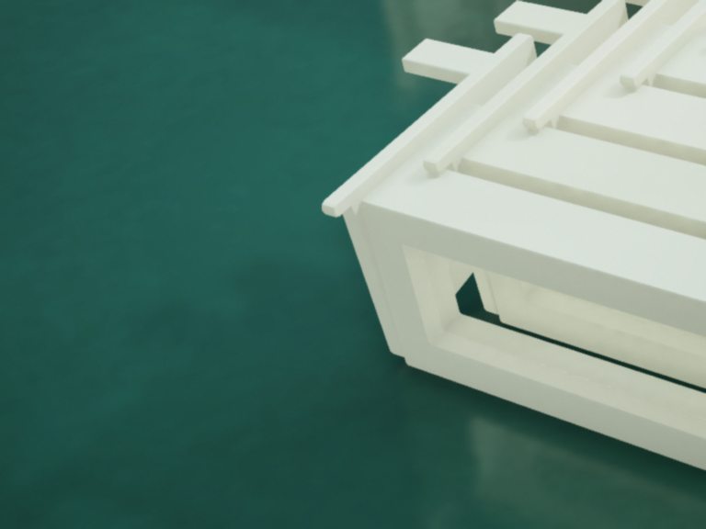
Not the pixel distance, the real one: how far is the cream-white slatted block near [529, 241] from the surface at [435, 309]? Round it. 5 centimeters.
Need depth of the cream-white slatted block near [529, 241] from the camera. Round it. 42 centimeters.
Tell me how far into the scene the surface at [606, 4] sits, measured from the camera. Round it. 49 centimeters.
